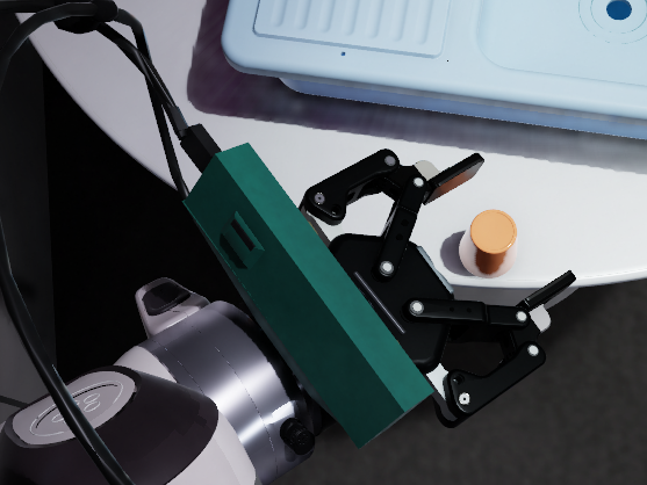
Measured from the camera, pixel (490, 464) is 1731 mm away.
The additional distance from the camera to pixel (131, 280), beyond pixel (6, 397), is 297 mm.
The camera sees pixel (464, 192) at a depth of 745 mm.
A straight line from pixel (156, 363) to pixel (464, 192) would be 356 mm long.
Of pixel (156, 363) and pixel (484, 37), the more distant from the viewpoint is pixel (484, 37).
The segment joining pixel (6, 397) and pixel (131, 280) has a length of 370 mm.
